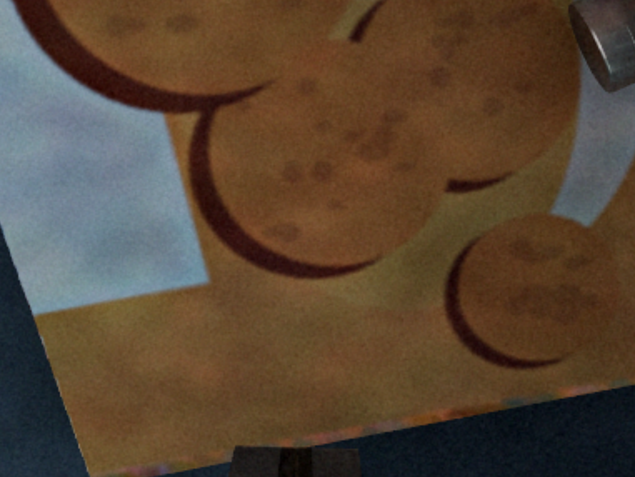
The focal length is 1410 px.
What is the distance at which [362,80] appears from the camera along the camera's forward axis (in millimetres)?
176

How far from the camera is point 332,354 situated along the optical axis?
0.185 metres

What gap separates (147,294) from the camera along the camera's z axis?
0.597ft

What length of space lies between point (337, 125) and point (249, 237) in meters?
0.018

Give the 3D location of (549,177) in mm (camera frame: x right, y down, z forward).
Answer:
(29, -8, 181)

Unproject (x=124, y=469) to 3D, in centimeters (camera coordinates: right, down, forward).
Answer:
(-2.6, 3.1, 18.8)

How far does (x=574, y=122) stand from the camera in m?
0.179

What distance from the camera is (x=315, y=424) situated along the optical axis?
7.38 inches

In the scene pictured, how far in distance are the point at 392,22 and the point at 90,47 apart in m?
0.037

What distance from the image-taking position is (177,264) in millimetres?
181

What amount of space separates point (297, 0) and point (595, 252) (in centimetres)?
5.0

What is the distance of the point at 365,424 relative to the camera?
18.8cm

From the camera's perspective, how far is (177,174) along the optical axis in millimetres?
178

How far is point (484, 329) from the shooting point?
0.185 m

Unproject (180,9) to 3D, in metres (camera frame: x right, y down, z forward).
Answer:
(-0.017, -0.028, 0.173)

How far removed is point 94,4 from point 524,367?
0.073 metres

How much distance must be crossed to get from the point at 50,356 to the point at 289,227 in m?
0.035

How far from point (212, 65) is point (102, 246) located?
0.027m
